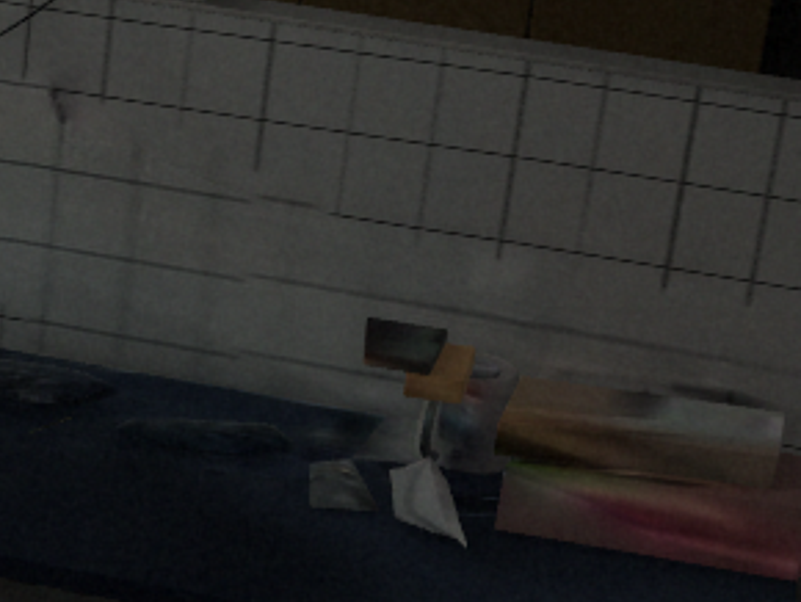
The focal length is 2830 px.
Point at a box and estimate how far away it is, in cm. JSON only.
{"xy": [678, 440], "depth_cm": 314.4}
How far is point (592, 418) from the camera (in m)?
3.195
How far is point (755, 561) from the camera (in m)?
3.124
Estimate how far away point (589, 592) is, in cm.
304.0
